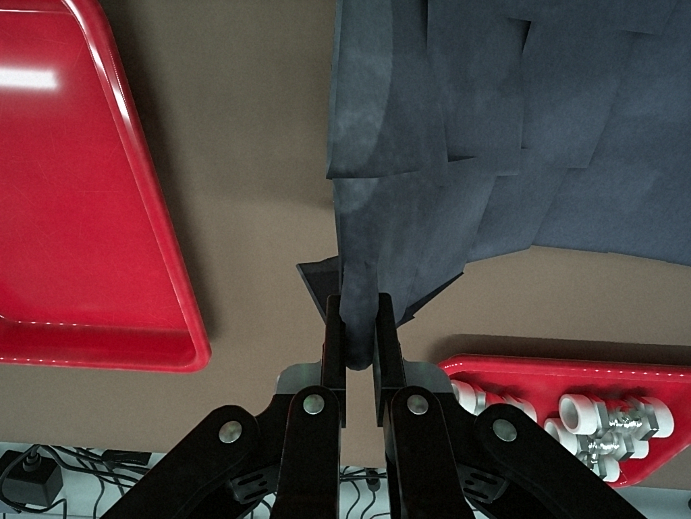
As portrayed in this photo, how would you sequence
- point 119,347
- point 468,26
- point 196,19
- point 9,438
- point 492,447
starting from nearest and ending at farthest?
point 492,447, point 468,26, point 196,19, point 119,347, point 9,438

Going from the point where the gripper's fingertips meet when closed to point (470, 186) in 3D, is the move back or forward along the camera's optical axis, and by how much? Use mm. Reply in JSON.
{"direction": "forward", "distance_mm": 63}

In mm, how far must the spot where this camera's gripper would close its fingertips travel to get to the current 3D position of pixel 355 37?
101

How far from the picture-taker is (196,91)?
0.747 ft

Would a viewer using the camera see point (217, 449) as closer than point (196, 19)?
Yes

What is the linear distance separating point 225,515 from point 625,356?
0.442 meters

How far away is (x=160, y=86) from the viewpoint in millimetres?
227

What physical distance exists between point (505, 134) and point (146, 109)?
0.234 metres

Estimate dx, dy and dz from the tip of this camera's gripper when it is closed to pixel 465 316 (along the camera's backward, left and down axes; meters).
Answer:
(-0.220, -0.117, 0.038)

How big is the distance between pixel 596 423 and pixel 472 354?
155mm

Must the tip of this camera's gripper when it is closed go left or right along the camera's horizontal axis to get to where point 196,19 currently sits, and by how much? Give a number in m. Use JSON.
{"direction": "left", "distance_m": 0.094}

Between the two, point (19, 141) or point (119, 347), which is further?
point (119, 347)

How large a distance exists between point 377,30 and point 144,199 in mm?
186

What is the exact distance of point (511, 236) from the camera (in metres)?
0.257

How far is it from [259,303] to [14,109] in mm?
232

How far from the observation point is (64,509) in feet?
2.405

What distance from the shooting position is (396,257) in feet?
0.483

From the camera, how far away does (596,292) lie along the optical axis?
0.318 metres

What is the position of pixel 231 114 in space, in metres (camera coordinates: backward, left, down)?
(-0.236, 0.079, -0.100)

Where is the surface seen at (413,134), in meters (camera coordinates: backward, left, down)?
(-0.144, -0.029, -0.053)

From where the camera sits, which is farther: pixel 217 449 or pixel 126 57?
pixel 126 57

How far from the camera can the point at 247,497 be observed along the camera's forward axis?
8.1 centimetres

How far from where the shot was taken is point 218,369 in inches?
16.19

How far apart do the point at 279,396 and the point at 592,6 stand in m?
0.245

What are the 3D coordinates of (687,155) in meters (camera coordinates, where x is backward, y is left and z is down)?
(-0.235, -0.237, -0.072)

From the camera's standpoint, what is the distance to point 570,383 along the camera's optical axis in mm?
396

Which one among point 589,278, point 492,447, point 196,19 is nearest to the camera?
point 492,447
